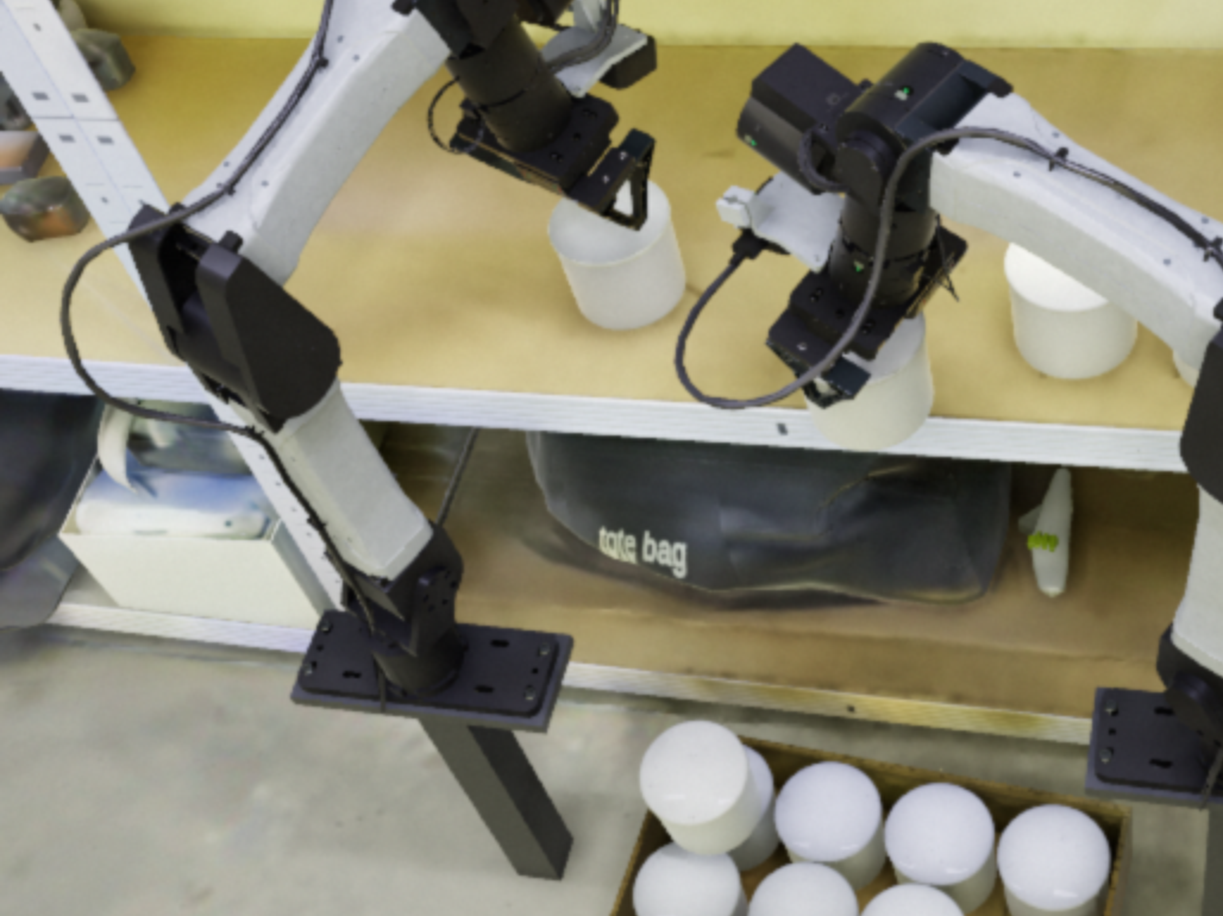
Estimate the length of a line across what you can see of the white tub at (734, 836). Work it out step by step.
Actual span ≈ 8.0 cm
Opposite edges: (678, 844), (761, 798)
Span in the image = √((761 - 678)² + (844 - 798)²) = 95 px
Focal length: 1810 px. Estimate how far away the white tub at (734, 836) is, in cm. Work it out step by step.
Depth = focal length × actual span / span in the image = 1810 × 8.0 / 95 = 152.4 cm
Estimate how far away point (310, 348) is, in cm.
108.4
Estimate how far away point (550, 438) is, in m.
1.56
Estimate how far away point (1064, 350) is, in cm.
125.6
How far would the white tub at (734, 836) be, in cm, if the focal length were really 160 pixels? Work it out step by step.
Depth = focal length × actual span / span in the image = 160 × 8.0 / 95 = 13.5 cm
